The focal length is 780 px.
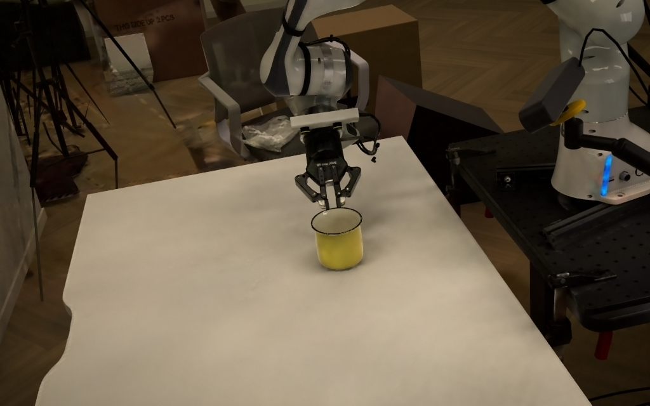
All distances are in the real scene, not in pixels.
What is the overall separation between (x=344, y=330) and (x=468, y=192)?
1899mm

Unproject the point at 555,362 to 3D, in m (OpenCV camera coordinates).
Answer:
(0.342, 0.238, 1.156)

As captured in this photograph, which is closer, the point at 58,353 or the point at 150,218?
the point at 150,218

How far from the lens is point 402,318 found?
1.302m

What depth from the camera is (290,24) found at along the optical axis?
1.404 meters

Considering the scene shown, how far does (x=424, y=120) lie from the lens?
2.894 metres

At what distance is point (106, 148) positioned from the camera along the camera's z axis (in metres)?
2.891

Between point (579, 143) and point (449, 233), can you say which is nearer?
point (579, 143)

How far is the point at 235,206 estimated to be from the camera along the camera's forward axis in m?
1.752

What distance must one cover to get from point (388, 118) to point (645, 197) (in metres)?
1.713

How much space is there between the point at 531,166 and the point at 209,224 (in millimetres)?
688

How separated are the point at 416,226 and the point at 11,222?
2.015 meters

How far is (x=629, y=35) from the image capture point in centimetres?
117.0

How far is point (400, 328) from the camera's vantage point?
1276 millimetres

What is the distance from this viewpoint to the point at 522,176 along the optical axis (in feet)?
4.936

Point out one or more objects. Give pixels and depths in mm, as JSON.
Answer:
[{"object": "yellow mug", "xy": [329, 222], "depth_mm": 1495}, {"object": "crumpled bag", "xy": [274, 127], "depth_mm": 2876}]

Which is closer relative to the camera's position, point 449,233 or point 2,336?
point 449,233

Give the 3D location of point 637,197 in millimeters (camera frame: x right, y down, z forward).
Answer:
(542, -9, 1347)
